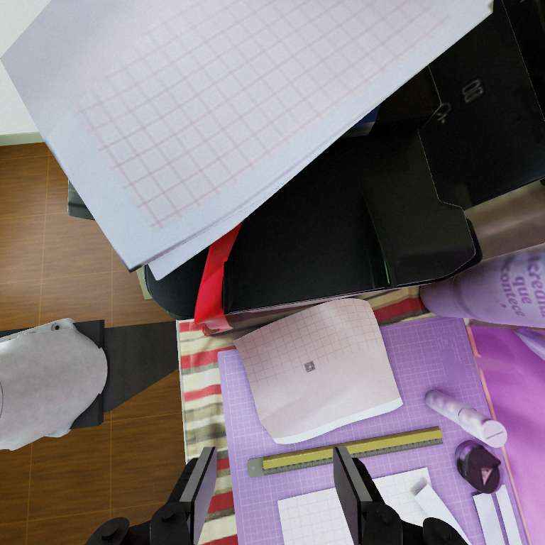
What lateral offset separates the lilac glue stick located at column 438, row 398 from the gripper's fingertips?
Answer:
Right: 26.4 centimeters.
gripper to the pink grid paper sheet located at column 306, row 398: go left or go right?
Answer:
Right.
In 3D, how far are the fingertips from the dark rounded disc?
Answer:
Around 44.9 centimeters.
How far left or right of the fingertips is the red ribbon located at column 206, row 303?
Answer:
Left: 5.8 centimeters.
Relative to where the hand is now, is the ruler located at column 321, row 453 left or right?
Answer:
Right.
